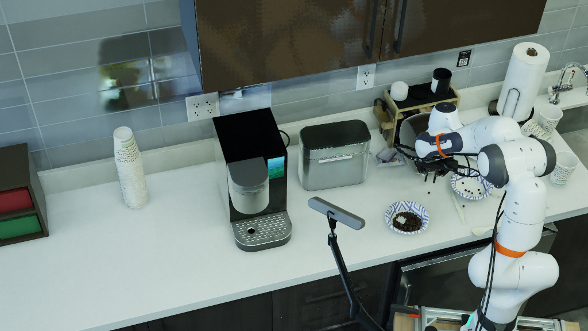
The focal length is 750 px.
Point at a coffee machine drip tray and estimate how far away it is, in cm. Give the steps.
Location: (260, 231)
Opposite edges: (233, 238), (292, 226)
Size in pixels = √((292 − 233)² + (238 − 226)²) = 60 px
Physical size ≈ 20.4 cm
Depth = focal length × physical size ÷ size in pixels = 750 × 20.4 ÷ 60 = 255.0 cm
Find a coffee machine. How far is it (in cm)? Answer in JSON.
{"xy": [259, 173], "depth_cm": 234.0}
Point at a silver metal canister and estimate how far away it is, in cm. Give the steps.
Location: (345, 156)
Opposite edges: (298, 160), (369, 150)
Size in pixels = √((369 − 298)² + (160 − 150)²) = 72 px
Physical size ≈ 25.4 cm
Depth = focal length × physical size ÷ size in pixels = 750 × 25.4 ÷ 72 = 264.6 cm
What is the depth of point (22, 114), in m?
2.449
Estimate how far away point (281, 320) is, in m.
2.649
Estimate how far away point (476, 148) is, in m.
2.214
